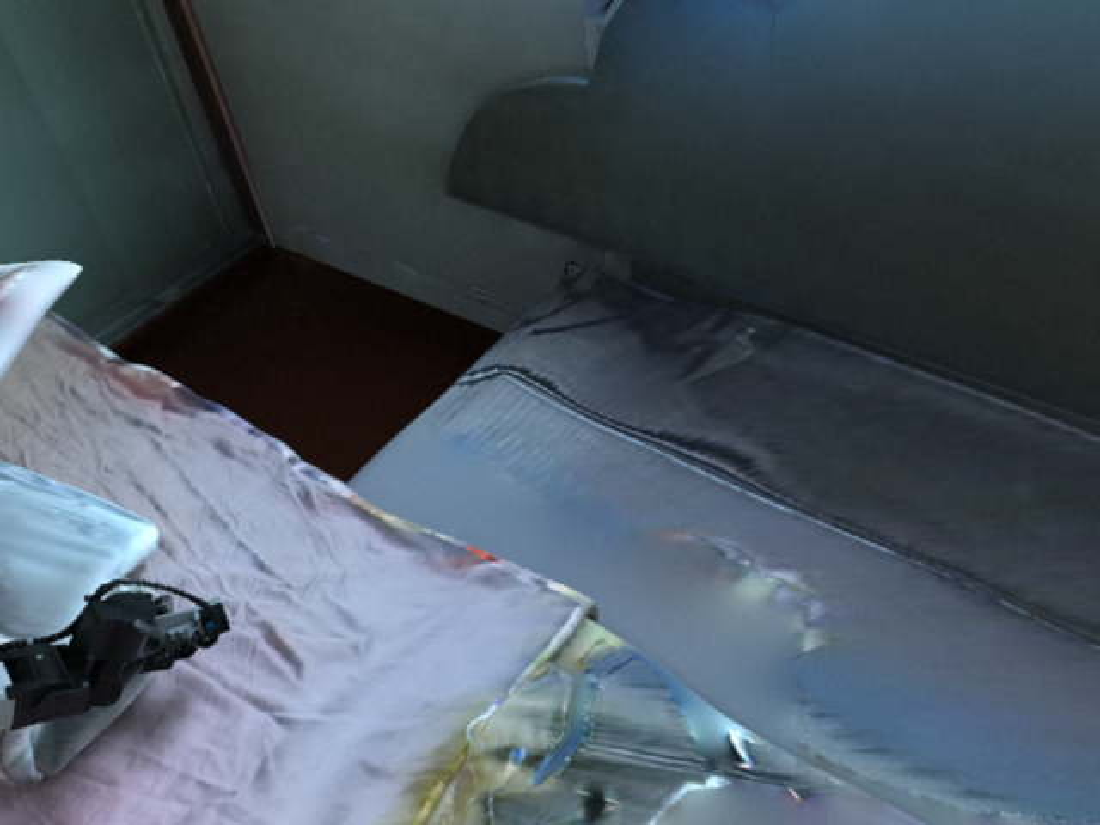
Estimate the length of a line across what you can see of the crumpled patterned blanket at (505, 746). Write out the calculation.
Physical size ≈ 9.9 cm
Endpoints: (480, 720), (537, 779)
Size in pixels = √((537 - 480)² + (779 - 720)²) = 82 px
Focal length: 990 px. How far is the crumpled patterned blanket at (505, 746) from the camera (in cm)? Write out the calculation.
Depth = focal length · physical size / size in pixels = 990 · 9.9 / 82 = 119.5 cm
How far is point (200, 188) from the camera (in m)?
2.552
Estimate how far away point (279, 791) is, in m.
1.158
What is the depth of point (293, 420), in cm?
220.8
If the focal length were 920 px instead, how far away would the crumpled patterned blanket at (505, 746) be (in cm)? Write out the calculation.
Depth = focal length · physical size / size in pixels = 920 · 9.9 / 82 = 111.1 cm
